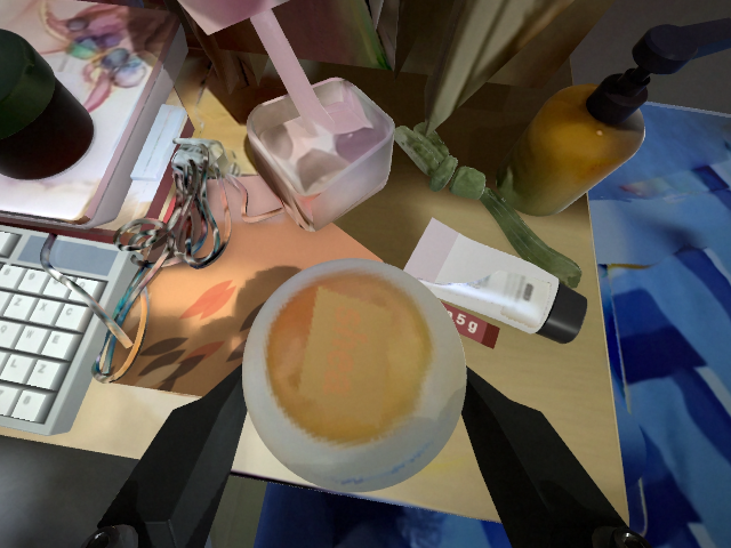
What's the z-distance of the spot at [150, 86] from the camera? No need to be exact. 25 cm.
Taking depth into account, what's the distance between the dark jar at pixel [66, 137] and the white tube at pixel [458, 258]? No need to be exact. 30 cm.
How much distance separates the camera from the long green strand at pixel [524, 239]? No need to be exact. 26 cm.
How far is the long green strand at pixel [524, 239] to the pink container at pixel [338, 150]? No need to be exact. 17 cm.
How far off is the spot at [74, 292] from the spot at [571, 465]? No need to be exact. 28 cm.
